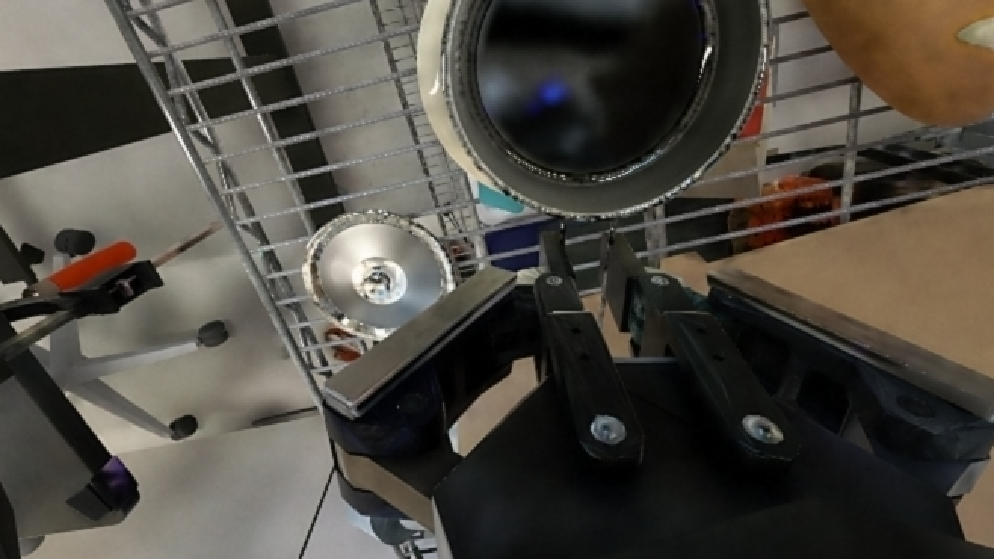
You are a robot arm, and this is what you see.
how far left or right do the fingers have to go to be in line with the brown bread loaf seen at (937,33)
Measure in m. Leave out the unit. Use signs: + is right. 0.147
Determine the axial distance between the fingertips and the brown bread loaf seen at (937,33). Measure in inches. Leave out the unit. 1.6
